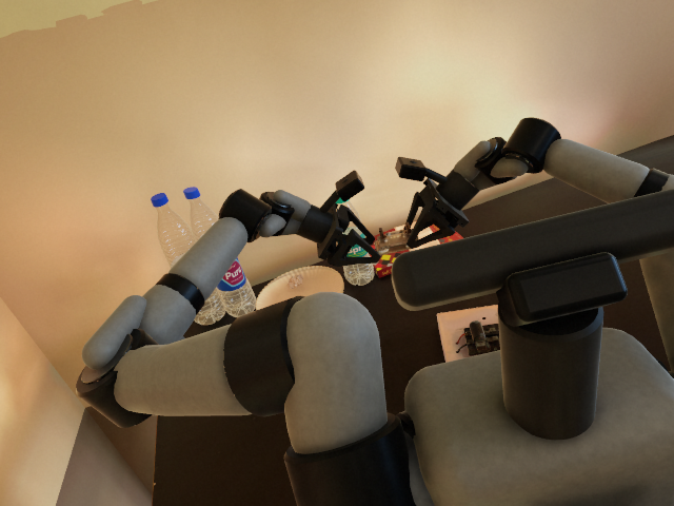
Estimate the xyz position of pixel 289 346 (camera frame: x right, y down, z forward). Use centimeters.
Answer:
(-3.5, 6.9, 35.0)

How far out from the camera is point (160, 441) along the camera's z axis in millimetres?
796

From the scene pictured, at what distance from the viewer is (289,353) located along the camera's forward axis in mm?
349

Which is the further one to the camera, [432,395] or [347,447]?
[432,395]

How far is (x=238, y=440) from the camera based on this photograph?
0.761 m

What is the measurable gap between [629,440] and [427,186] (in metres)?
0.550

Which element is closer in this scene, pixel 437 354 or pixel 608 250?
pixel 608 250

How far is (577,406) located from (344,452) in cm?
15.5

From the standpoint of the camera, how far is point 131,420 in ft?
1.603

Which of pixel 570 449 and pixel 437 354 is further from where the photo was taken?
pixel 437 354

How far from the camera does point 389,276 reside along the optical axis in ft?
3.394

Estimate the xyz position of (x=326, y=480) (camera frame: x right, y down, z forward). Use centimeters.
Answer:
(-0.7, 15.7, 33.0)

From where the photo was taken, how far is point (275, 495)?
0.665m

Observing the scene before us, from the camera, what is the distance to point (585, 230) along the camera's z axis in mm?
269

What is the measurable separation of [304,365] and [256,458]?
45.8 cm

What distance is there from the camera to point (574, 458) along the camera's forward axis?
0.316 m

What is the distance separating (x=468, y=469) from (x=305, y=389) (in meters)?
0.123
